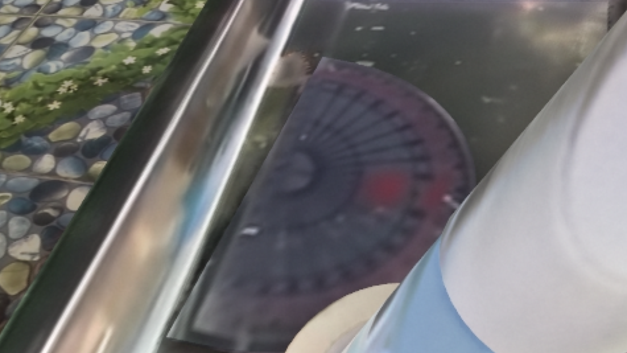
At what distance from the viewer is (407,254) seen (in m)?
0.142

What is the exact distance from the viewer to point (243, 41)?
0.629ft

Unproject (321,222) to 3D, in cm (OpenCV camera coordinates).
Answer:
(0.2, 1.2, 15.0)

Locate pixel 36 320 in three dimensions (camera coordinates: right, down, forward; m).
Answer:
(-0.056, 0.029, 0.119)

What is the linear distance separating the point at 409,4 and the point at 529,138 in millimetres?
171

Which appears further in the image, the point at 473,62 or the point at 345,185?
the point at 473,62

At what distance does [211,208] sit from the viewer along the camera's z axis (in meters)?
0.159

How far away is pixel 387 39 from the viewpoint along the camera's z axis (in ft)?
0.670

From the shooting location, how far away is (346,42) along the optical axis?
20.5 centimetres

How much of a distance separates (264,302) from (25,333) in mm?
50

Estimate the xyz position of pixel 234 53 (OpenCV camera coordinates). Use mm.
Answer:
(-25, -39, 186)

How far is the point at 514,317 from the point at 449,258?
0.034 ft

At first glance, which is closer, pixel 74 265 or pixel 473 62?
pixel 74 265

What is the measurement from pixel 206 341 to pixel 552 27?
0.153m

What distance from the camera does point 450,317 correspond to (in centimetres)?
6.9

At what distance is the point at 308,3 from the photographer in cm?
22.2

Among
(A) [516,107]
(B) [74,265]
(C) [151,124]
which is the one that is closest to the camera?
(B) [74,265]

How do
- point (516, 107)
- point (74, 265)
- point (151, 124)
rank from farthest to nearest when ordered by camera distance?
point (516, 107) > point (151, 124) > point (74, 265)

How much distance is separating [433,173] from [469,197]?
0.297ft

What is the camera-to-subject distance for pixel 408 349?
7.8cm

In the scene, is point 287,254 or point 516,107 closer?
point 287,254

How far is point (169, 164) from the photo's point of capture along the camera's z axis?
0.504 ft
